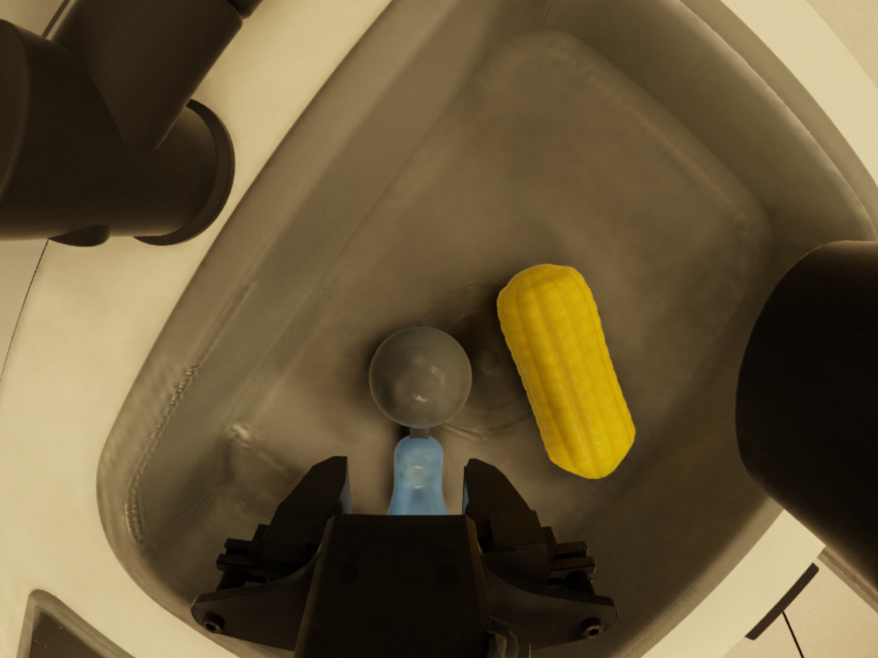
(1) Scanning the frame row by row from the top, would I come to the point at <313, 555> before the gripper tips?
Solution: nope
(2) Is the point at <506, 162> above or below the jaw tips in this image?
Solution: above
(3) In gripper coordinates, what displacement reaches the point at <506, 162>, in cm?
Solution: right: 4 cm, up: 11 cm, forward: 3 cm
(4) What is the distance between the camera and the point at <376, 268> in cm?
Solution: 17 cm
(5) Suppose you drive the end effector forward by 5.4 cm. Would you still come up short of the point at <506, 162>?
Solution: nope
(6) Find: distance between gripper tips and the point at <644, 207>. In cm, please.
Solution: 13 cm
